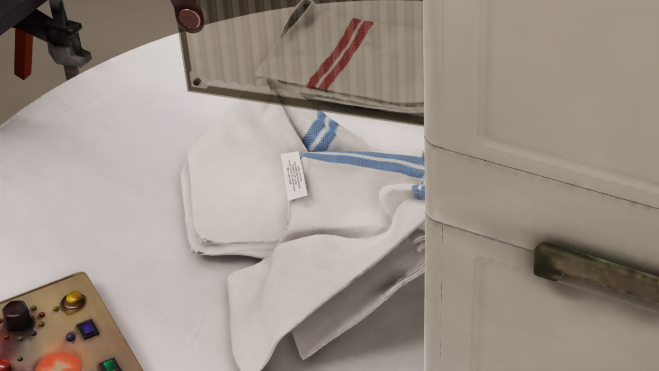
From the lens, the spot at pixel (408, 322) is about 118.6 cm away.
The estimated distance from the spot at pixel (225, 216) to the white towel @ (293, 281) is 15.8 cm.
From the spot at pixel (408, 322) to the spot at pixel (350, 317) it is 7.8 cm.
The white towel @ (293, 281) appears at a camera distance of 115.2 cm.
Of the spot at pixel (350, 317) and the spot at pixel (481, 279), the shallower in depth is the spot at pixel (481, 279).
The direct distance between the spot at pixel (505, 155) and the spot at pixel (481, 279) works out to 11.3 cm.
